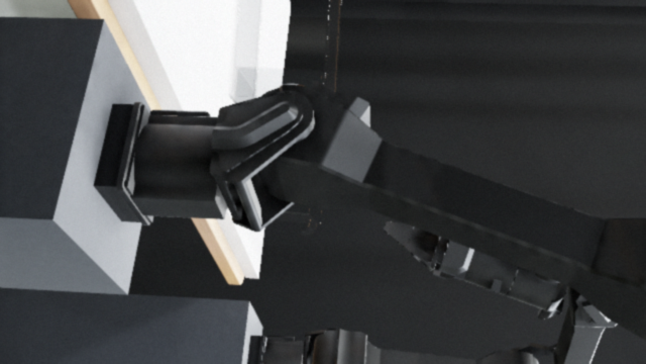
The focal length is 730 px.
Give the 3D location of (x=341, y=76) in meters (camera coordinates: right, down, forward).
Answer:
(0.060, -0.338, 2.345)

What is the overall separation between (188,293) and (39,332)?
3.241 ft

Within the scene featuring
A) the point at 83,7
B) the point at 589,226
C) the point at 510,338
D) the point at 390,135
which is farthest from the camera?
the point at 390,135

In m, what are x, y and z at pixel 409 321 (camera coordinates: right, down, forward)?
(0.228, 0.367, 1.936)

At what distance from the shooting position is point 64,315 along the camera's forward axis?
40.68 inches

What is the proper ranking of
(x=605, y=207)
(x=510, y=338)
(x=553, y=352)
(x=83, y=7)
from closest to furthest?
(x=83, y=7)
(x=553, y=352)
(x=510, y=338)
(x=605, y=207)

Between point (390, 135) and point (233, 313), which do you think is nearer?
point (233, 313)

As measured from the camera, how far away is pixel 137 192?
473 millimetres

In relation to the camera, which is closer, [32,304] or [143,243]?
[32,304]

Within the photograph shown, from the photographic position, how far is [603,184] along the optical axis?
6.960 ft

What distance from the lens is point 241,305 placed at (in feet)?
3.360

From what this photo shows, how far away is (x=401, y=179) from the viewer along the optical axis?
0.463m

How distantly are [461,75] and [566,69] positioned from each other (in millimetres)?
334

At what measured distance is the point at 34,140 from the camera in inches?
17.06

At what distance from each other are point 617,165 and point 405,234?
150.6cm

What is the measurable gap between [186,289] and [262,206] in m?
1.554

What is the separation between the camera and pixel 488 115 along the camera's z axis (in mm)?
2241

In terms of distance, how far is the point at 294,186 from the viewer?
49.1 cm

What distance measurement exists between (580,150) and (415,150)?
487 mm

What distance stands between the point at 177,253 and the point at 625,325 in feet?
5.683

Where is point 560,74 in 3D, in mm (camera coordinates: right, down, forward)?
(749, -339, 2305)

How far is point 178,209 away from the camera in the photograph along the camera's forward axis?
0.486 metres

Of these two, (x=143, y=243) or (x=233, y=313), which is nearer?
(x=233, y=313)
